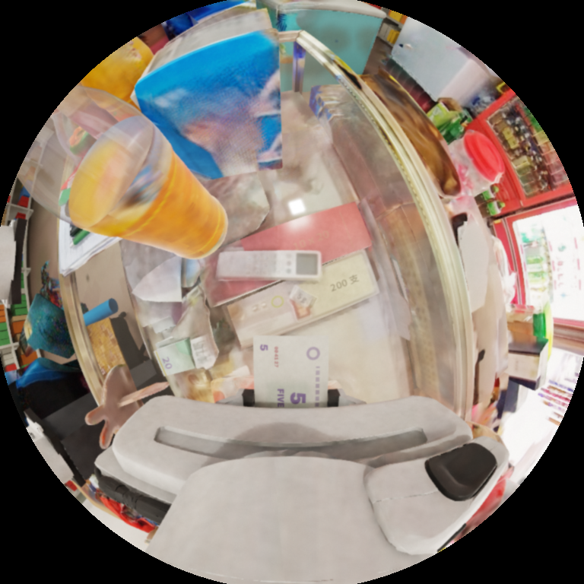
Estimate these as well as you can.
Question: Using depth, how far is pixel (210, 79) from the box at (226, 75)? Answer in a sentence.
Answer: Between pixel (210, 79) and the box at (226, 75), the distance is 1.0 centimetres.

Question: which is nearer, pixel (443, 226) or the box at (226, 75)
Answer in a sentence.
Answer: The nearer to the camera, of pixel (443, 226) and the box at (226, 75), is the box at (226, 75).

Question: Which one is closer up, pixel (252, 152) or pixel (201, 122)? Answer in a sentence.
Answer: Looking at pixel (252, 152) and pixel (201, 122), what sits nearer the lens is pixel (201, 122).

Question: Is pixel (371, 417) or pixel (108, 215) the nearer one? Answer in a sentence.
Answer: Between pixel (371, 417) and pixel (108, 215), the one more in the foreground is pixel (108, 215).

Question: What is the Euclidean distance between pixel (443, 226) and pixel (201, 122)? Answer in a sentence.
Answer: In the real scene, pixel (443, 226) and pixel (201, 122) are separated by 27.7 centimetres, point to point.

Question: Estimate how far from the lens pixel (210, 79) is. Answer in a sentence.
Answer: The depth of pixel (210, 79) is 6.7 centimetres.

